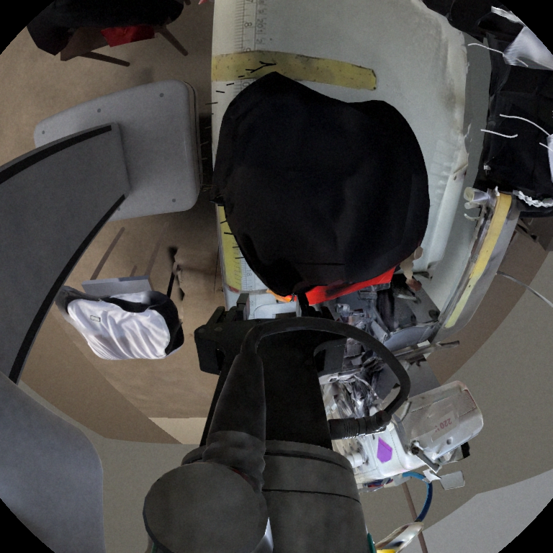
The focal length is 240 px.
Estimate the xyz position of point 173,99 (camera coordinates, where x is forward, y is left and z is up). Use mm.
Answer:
(464, 258, 445)

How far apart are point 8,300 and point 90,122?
1.794ft

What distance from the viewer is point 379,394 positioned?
25.5 centimetres

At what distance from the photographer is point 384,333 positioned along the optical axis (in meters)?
0.257

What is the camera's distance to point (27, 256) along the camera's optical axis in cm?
21.0

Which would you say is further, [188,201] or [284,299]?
[188,201]

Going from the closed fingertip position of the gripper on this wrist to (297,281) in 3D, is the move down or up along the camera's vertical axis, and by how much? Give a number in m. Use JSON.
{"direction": "up", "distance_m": 0.020}

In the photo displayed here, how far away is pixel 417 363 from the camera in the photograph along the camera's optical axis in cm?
28.4

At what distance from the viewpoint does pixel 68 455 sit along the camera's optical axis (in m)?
0.082

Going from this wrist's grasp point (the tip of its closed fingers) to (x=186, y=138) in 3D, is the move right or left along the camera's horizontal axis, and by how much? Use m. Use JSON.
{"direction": "left", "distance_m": 0.235}

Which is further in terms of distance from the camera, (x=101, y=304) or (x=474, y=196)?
(x=101, y=304)

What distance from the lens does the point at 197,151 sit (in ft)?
2.162

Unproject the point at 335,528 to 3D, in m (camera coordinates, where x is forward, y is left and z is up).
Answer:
(0.030, -0.012, -0.052)

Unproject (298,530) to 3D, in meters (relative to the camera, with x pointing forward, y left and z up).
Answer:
(0.029, -0.004, -0.049)

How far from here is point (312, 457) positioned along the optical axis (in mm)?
49

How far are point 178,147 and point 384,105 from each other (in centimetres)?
58.1

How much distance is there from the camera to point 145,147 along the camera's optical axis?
52.8 cm

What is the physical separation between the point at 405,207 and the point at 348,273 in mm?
65

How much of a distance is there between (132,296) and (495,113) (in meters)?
0.787

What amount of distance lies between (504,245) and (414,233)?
0.147m

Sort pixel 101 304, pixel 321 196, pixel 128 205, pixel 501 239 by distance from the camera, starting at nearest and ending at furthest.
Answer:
1. pixel 321 196
2. pixel 501 239
3. pixel 101 304
4. pixel 128 205

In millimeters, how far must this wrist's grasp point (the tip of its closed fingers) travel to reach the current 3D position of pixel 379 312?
152

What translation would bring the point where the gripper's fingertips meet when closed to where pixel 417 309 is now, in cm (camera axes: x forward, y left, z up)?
(8.3, -18.9, -2.0)

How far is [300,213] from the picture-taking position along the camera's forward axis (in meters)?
0.124

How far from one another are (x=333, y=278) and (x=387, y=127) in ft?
0.355

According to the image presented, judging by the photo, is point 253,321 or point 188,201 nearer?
point 253,321

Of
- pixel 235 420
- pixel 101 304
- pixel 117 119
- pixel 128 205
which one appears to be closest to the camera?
pixel 235 420
